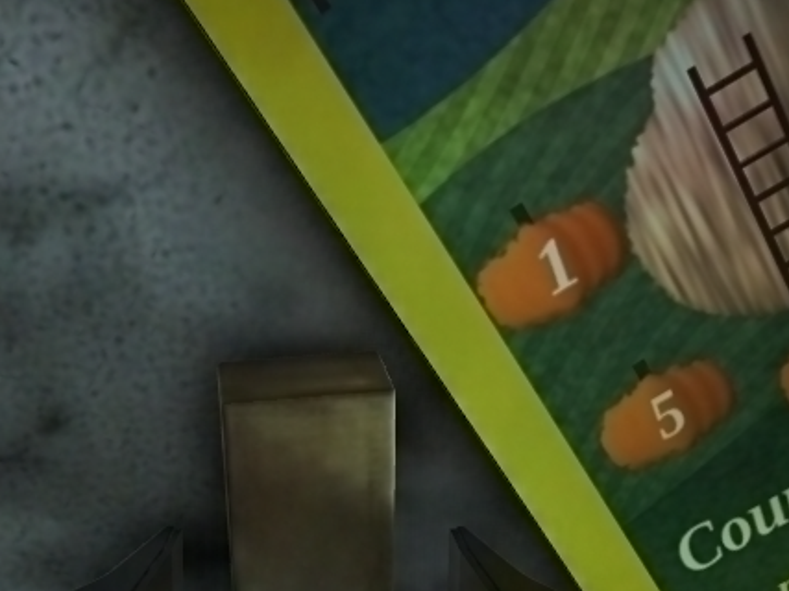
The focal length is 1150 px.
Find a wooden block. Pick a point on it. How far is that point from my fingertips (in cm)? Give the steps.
Where the fingertips would meet: pixel (316, 564), depth ≈ 18.3 cm
Wooden block: pixel (281, 447), depth ≈ 16.2 cm
Forward = object depth - fingertip depth = 16.2 - 18.3 = -2.1 cm
Right of the fingertips ≈ -0.5 cm
Down from the fingertips ≈ -2.0 cm
Straight-line distance = √(forward² + right² + down²) = √((-2.1)² + (-0.5)² + (-2.0)²) = 2.9 cm
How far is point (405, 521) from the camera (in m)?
0.188
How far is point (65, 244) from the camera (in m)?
0.160
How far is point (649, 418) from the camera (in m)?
0.175
